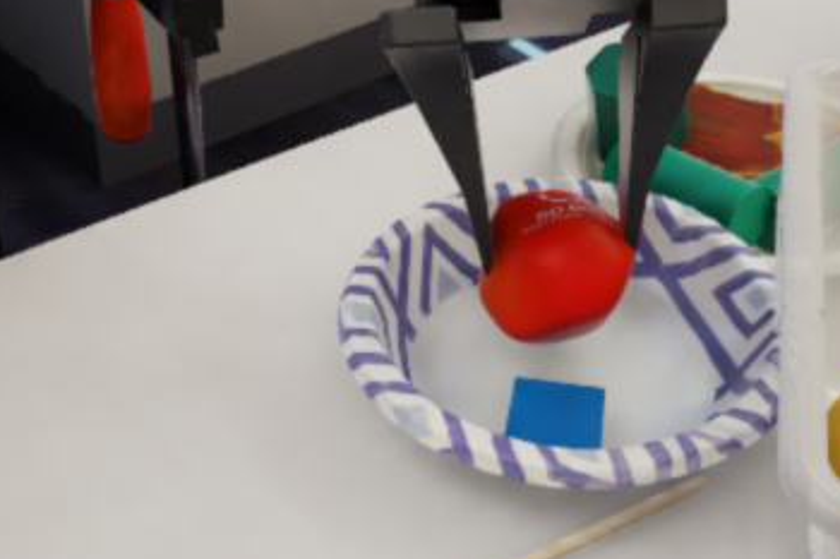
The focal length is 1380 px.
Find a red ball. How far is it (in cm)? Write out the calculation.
Pixel: (558, 241)
Edge pixels: (539, 345), (573, 192)
Span in the image = sqrt((573 - 539)**2 + (345 - 192)**2) = 157 px
True span ~ 5.2 cm
Depth = focal length * true span / span in the image = 1380 * 5.2 / 157 = 45.7 cm
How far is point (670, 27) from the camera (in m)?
0.371
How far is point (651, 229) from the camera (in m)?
0.501
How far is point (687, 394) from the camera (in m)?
0.468
